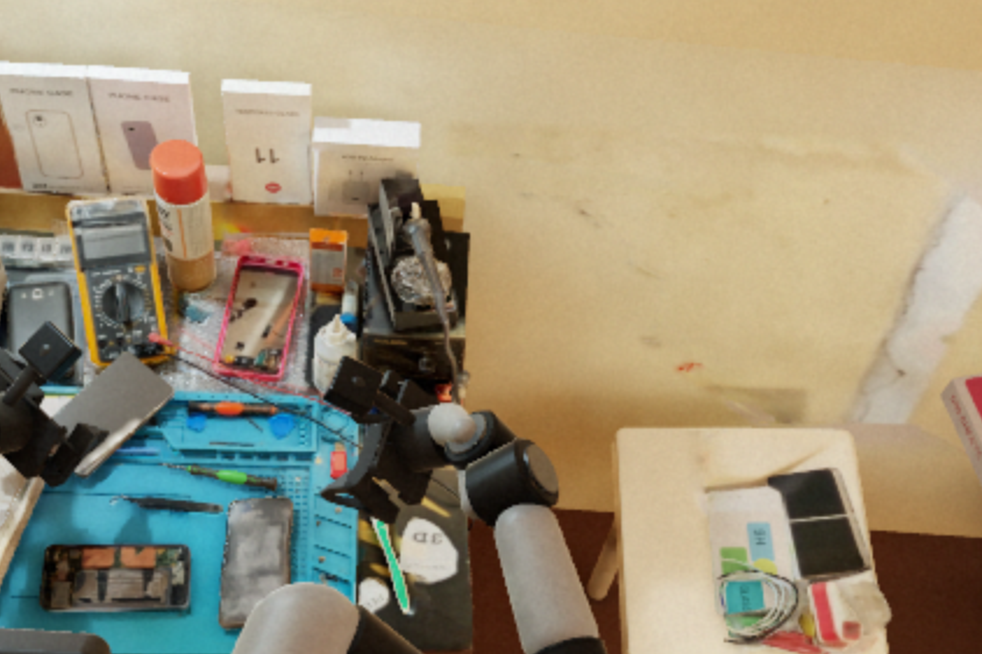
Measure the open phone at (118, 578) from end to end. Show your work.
Actual span ≈ 14.9 cm
Edges: (42, 578), (190, 578)
Apparent span = 190 - 42 = 148 px
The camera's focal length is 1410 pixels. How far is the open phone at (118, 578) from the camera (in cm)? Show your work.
Distance = focal length * actual span / apparent span = 1410 * 14.9 / 148 = 142.0 cm
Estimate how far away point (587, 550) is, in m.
2.349
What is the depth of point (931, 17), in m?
1.414
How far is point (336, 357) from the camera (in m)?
1.522
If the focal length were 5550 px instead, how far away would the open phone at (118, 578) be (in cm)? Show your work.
Distance = focal length * actual span / apparent span = 5550 * 14.9 / 148 = 558.8 cm
